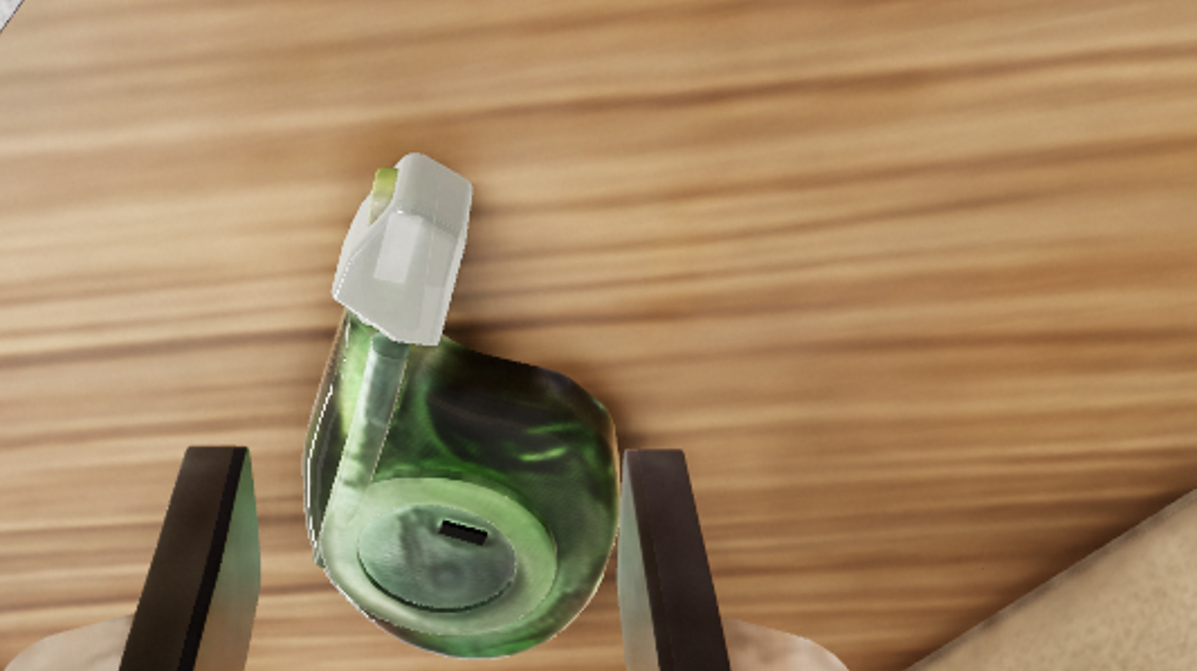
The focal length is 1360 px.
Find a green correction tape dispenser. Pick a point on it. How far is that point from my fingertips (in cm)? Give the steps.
Where the fingertips would meet: pixel (437, 501), depth ~ 16.2 cm
Green correction tape dispenser: pixel (421, 440), depth ~ 17.7 cm
Forward = object depth - fingertip depth = 17.7 - 16.2 = 1.5 cm
Right of the fingertips ~ -0.3 cm
Down from the fingertips ~ -0.5 cm
Total distance = sqrt(forward**2 + right**2 + down**2) = sqrt(1.5**2 + (-0.3)**2 + (-0.5)**2) = 1.6 cm
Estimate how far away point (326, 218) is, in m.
0.167
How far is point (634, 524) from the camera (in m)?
0.145
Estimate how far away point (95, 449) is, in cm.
19.5
